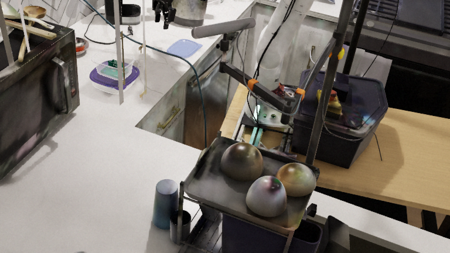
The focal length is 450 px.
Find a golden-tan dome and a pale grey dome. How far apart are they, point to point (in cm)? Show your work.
Golden-tan dome: pixel (293, 179), depth ≈ 108.3 cm
Pale grey dome: pixel (271, 202), depth ≈ 101.7 cm
Offset across the image ≈ 7.4 cm
Depth offset = 108.3 - 101.7 = 6.6 cm
Straight-line distance = √(offset across the image² + depth offset²) = √(7.4² + 6.6²) = 9.9 cm
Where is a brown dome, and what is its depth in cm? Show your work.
Position in the image: (246, 163)
Opposite edges: (221, 161), (263, 161)
Apparent size = 263 - 221 = 42 px
True size ≈ 10.7 cm
Distance from the camera = focal length × true size / apparent size = 450 × 10.7 / 42 = 114.6 cm
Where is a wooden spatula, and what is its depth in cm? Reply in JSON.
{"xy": [47, 35], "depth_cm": 133.1}
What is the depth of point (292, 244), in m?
1.05
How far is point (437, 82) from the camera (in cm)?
244.5
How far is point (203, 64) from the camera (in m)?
2.14
